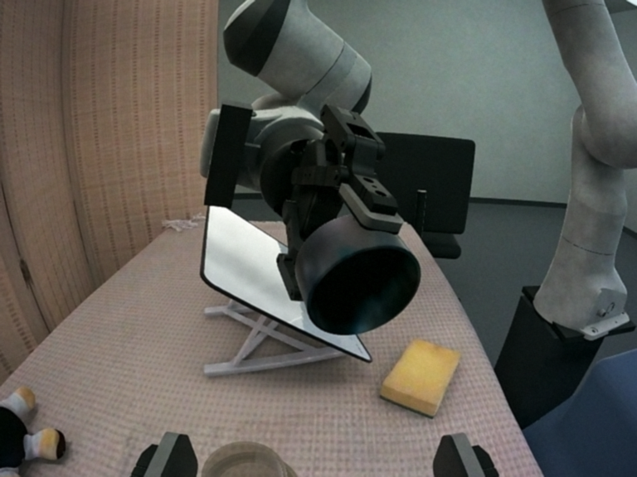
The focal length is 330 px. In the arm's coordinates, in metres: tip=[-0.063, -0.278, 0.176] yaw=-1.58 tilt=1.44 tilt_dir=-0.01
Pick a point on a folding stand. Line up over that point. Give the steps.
Folding stand: at (312, 355)
Going straight down, the gripper lands: below the picture
Gap right in the picture ≈ -0.005 m
Gap up in the picture ≈ 0.260 m
Picture right, in the arm's axes = (cos(yaw), sin(yaw)) = (cos(-1.58), sin(-1.58)) = (-0.009, -1.000)
Picture up, in the arm's axes = (-sin(yaw), cos(yaw)) = (1.000, -0.009)
Move = gap right × picture right + gap up × picture up = -0.005 × (-0.009, -1.000) + 0.260 × (1.000, -0.009) = (0.260, 0.003) m
Goal = tip + move = (-0.063, -0.278) + (0.260, 0.003) = (0.197, -0.275) m
Length of the move = √(0.260² + 0.003²) = 0.260 m
Lined up before moving (within 0.02 m)? 0.260 ≥ 0.02, so no
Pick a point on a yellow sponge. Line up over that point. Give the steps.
Yellow sponge: at (422, 387)
Going straight down, the gripper lands: below the picture
Gap right in the picture ≈ 0.120 m
Gap up in the picture ≈ 0.179 m
Picture right, in the arm's axes = (cos(yaw), sin(yaw)) = (cos(-1.58), sin(-1.58)) = (-0.009, -1.000)
Picture up, in the arm's axes = (-sin(yaw), cos(yaw)) = (1.000, -0.009)
Move = gap right × picture right + gap up × picture up = 0.120 × (-0.009, -1.000) + 0.179 × (1.000, -0.009) = (0.178, -0.122) m
Goal = tip + move = (-0.063, -0.278) + (0.178, -0.122) = (0.115, -0.400) m
Length of the move = √(0.178² + (-0.122)²) = 0.216 m
Lined up before moving (within 0.02 m)? 0.216 ≥ 0.02, so no
